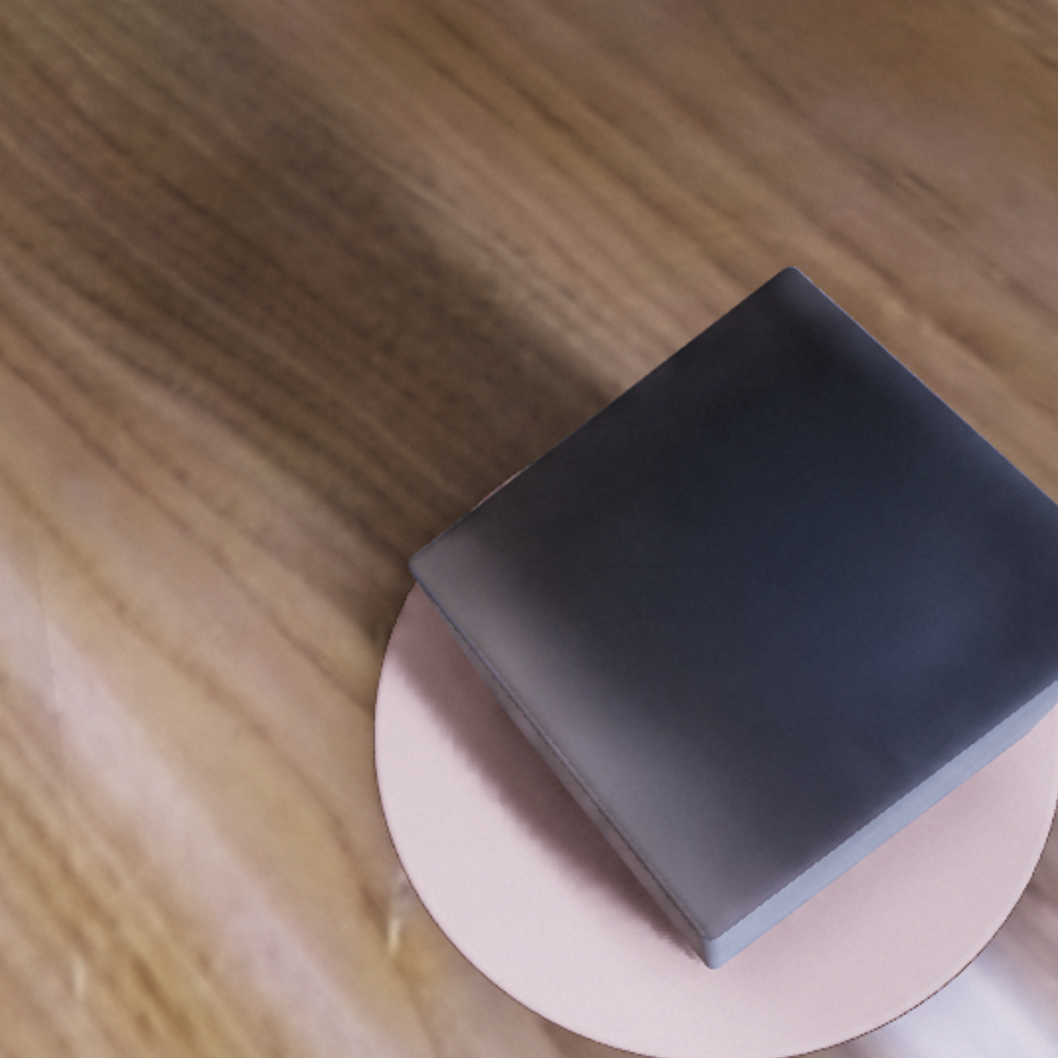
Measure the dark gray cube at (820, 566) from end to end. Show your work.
Physical span ≈ 5.6 cm
Edge pixels: (554, 773), (984, 439)
Span in pixels = √((984 - 554)² + (773 - 439)²) = 544 px
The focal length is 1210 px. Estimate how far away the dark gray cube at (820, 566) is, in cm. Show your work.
Depth = focal length · physical span / span in pixels = 1210 · 5.6 / 544 = 12.5 cm
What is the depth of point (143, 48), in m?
0.247
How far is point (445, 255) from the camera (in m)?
0.215
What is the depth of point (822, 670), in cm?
12.2
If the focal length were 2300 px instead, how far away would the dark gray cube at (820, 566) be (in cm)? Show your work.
Depth = focal length · physical span / span in pixels = 2300 · 5.6 / 544 = 23.7 cm
